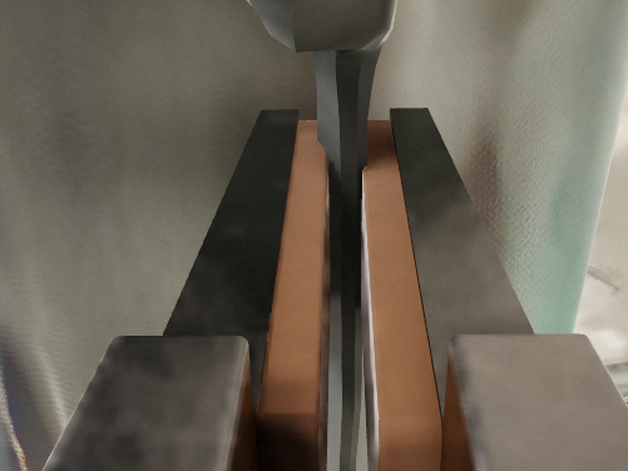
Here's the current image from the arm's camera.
Prompt: please estimate depth for the dark angled strip at pixel <301, 1>
Response: I'd say 5 cm.

Prompt: In terms of distance from the camera, does the spot at pixel <321, 49> exceed the spot at pixel <127, 132>?
Response: nope

Prompt: Find the depth of the spot at pixel <13, 266>.
Response: That's 11 cm.

